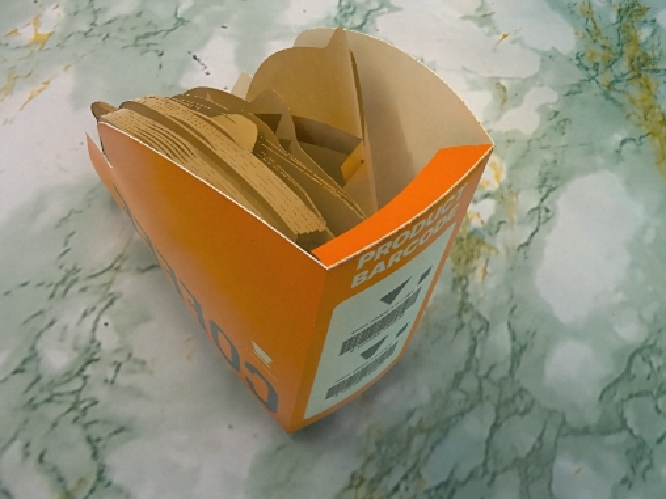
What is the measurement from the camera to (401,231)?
0.558 feet

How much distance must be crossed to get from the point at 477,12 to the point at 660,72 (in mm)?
98

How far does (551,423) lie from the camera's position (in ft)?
0.922

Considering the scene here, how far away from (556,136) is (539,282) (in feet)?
0.266

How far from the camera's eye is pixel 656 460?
28.1 centimetres

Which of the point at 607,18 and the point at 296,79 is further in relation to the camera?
the point at 607,18

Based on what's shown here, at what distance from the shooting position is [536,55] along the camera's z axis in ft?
1.274

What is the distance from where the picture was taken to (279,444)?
25.8 centimetres

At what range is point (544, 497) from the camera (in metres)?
0.266

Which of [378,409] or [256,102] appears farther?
[378,409]

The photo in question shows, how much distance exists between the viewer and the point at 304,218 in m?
0.181

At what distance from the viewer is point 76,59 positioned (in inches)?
12.88

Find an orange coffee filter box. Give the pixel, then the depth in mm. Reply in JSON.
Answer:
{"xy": [331, 333], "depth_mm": 196}

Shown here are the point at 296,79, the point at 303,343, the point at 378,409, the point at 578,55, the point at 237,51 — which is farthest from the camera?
the point at 578,55

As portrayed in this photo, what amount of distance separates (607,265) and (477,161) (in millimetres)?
167

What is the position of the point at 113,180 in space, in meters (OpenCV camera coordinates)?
(-0.068, -0.022, 0.258)

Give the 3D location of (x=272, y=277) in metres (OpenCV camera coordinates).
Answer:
(-0.013, 0.006, 0.182)

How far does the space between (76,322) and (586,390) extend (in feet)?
0.579
